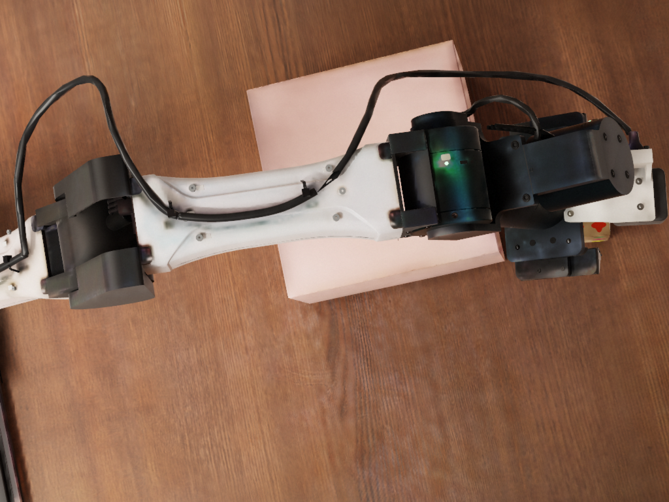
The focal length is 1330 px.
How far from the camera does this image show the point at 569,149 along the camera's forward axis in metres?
0.907

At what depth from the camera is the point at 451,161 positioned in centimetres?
89.6

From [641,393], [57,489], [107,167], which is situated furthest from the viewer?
[57,489]

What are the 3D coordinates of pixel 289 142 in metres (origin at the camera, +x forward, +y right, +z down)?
(1.125, -0.038, -0.091)

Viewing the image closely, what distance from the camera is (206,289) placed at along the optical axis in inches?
48.49

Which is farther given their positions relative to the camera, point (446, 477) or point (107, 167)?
point (446, 477)

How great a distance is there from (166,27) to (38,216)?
355 millimetres

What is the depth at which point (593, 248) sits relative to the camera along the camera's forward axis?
3.448 feet

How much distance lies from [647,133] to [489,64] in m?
0.155

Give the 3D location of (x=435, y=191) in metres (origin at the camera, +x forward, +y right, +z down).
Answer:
(0.894, 0.068, -0.040)

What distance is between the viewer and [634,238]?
1.173 meters

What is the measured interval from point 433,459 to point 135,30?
1.605 feet

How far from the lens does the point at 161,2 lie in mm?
1263

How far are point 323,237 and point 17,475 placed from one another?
0.476m

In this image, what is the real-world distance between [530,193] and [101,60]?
517 millimetres

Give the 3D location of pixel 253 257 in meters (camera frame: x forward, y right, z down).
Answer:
(1.227, -0.075, 0.006)

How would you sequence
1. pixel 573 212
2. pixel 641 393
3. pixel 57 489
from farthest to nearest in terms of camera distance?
pixel 57 489 > pixel 641 393 > pixel 573 212

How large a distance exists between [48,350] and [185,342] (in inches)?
5.27

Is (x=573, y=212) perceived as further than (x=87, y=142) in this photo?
No

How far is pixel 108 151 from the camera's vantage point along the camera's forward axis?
4.131 ft

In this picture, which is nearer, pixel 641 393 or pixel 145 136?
pixel 641 393

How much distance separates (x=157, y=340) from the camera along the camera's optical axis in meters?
1.235

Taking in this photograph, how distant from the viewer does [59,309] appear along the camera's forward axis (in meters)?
1.253
